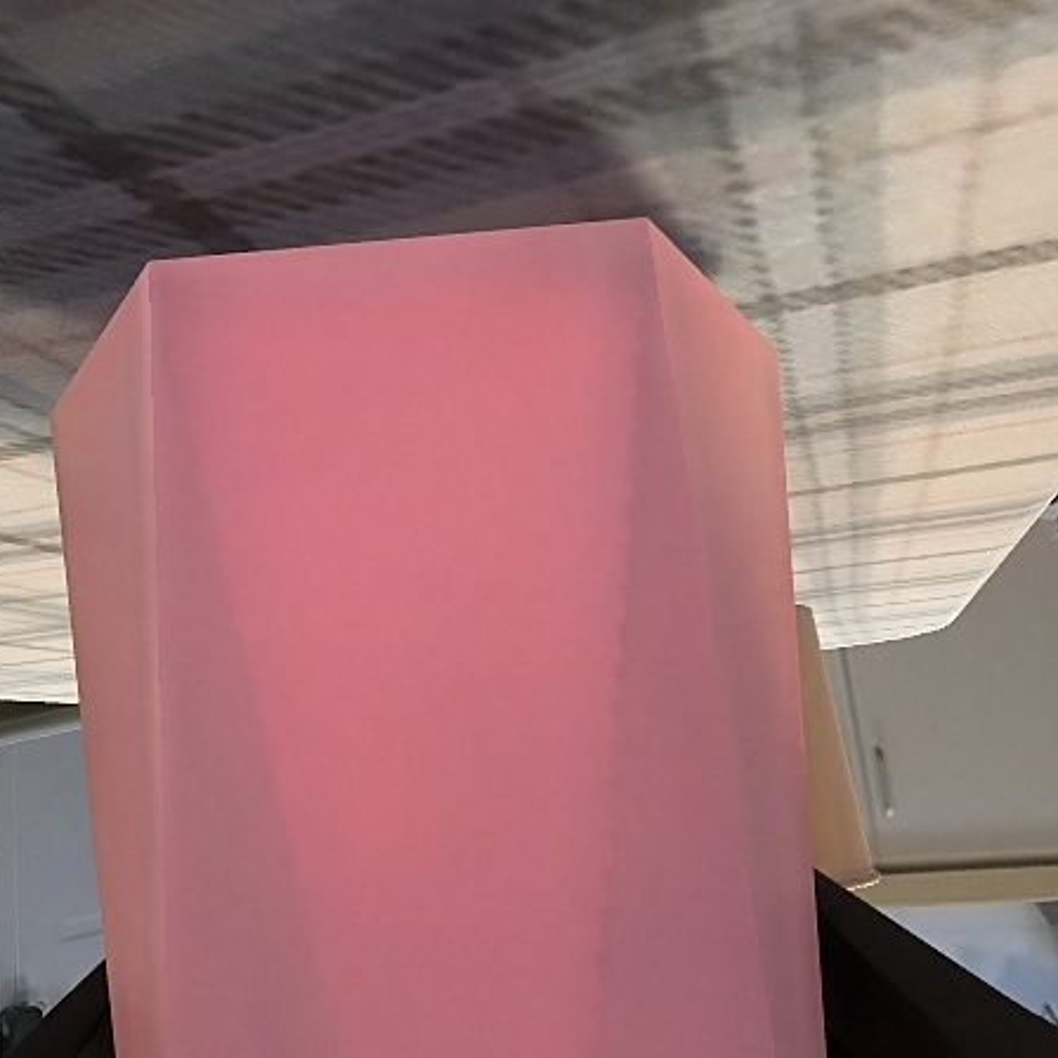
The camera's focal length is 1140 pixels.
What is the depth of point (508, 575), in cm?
7.9
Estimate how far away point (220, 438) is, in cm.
8.1
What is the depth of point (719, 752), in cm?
8.1
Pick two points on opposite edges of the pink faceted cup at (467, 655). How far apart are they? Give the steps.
True span ~ 6.1 cm
Endpoints: (78, 682), (795, 633)
Span in pixels = sqrt((795 - 78)**2 + (682 - 633)**2) = 719 px
